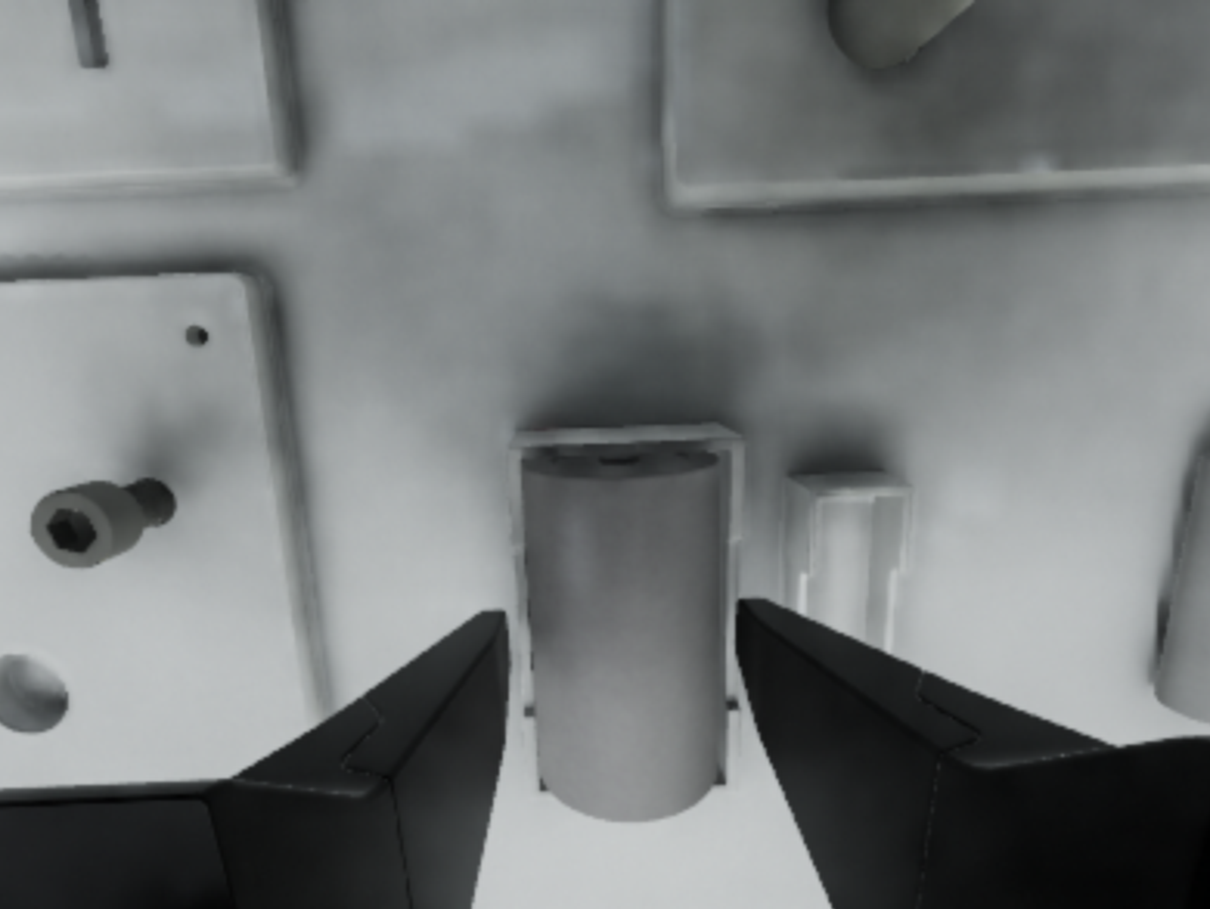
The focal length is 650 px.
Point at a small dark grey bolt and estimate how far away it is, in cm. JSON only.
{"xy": [113, 525], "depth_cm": 10.2}
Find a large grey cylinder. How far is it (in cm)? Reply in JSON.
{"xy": [618, 680], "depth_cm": 10.0}
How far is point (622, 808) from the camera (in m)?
0.10
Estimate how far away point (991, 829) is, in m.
0.05
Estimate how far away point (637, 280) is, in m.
0.12
